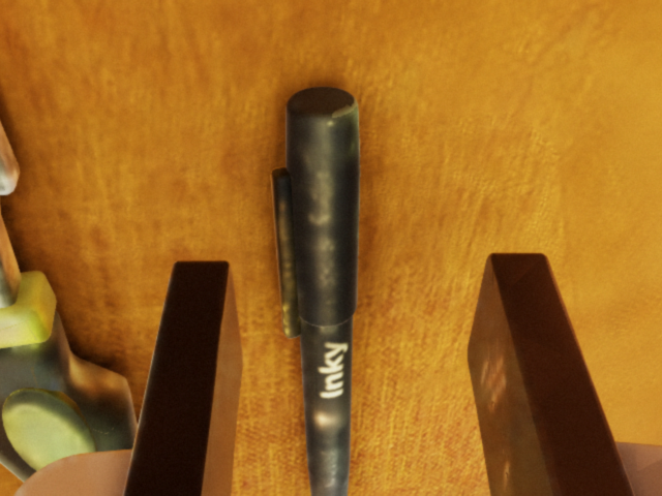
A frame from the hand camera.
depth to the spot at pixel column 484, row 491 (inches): 9
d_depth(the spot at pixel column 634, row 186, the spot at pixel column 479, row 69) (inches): 1
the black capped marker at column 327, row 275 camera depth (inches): 6
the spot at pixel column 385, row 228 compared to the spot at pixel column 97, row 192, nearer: spot at pixel column 97, row 192
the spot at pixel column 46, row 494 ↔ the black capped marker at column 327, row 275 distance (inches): 3
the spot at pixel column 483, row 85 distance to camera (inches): 6
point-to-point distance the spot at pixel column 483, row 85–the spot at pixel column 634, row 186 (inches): 2
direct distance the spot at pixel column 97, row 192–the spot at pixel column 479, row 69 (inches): 3
